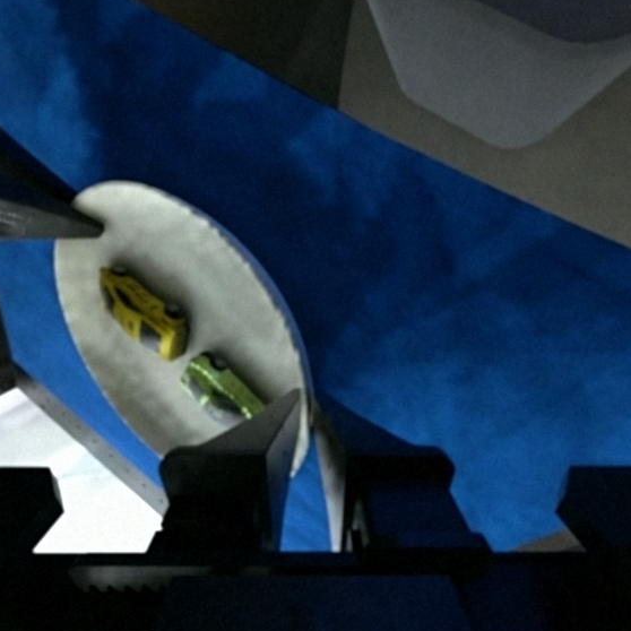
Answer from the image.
Estimate how far from the lens the yellow toy car at [156, 326] is. In centimetres, please. Round it. Number only. Answer: 16
distance camera pixel [112, 29]
In centimetres, please. Round it. Number only. Answer: 15
For the log: distance between the yellow toy car at [156, 326] and the green toy car at [217, 397], in centimetres? Round it. Number only. Answer: 6
